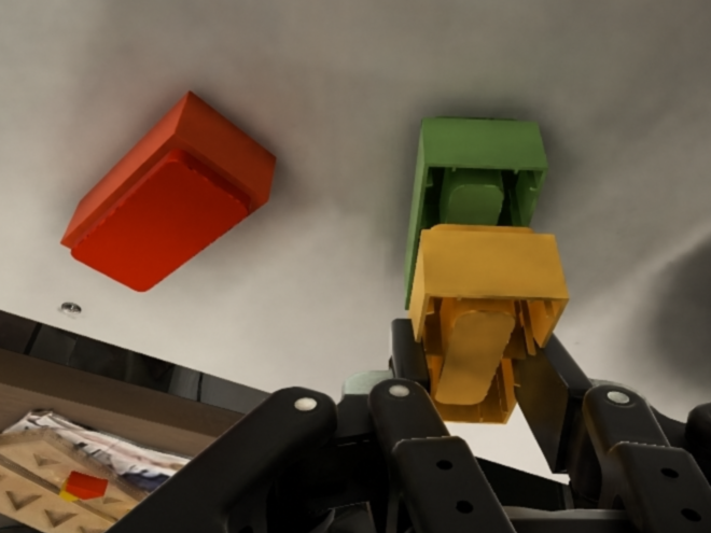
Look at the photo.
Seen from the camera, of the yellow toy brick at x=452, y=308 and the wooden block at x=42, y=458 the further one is the wooden block.
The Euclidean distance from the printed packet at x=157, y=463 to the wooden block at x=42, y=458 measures 0.10 metres.
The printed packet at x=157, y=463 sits 0.57 metres from the camera.
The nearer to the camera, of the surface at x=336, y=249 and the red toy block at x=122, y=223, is the red toy block at x=122, y=223.
